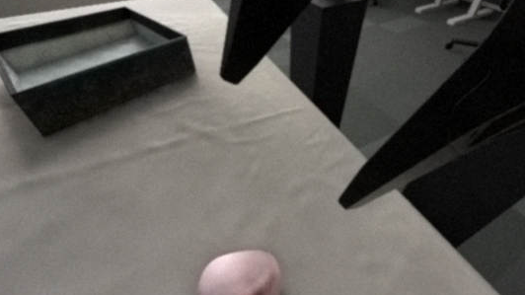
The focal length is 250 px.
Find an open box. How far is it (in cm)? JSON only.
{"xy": [38, 74], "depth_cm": 48.3}
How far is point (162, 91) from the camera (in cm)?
44.5
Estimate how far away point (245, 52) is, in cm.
12.5
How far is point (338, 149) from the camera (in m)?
0.344
